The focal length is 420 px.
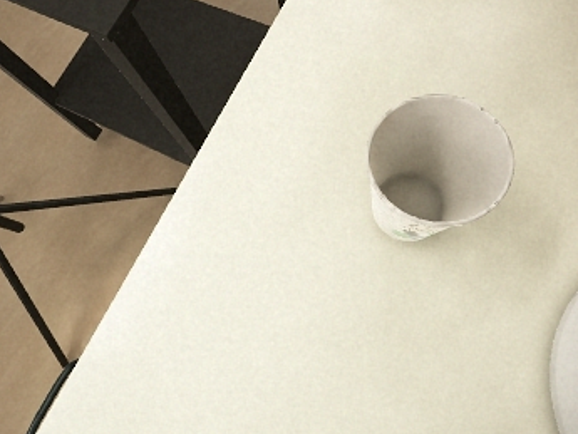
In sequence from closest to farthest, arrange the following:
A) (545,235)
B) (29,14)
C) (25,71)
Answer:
(545,235)
(25,71)
(29,14)

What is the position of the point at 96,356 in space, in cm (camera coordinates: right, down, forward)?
(-16.5, 11.9, 35.6)

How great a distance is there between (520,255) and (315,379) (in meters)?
0.190

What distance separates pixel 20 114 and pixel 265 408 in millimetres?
1561

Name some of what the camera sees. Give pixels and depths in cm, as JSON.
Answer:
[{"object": "paper cup", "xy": [456, 165], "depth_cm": 31.7}]

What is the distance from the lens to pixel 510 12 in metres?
0.402

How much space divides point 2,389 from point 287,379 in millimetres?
1289

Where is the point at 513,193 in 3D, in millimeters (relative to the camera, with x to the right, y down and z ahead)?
(185, -19, 359)

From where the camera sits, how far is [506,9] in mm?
404

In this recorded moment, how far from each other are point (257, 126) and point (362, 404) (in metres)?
0.254

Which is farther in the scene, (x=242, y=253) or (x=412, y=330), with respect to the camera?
(x=242, y=253)

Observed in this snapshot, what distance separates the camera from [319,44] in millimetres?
414

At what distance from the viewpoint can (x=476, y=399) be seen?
1.056ft

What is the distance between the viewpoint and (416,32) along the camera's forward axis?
0.407m

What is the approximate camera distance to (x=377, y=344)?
0.338m

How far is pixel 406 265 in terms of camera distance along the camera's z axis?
35.2 centimetres

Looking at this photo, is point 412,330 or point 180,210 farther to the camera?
point 180,210

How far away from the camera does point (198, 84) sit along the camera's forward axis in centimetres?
111.3
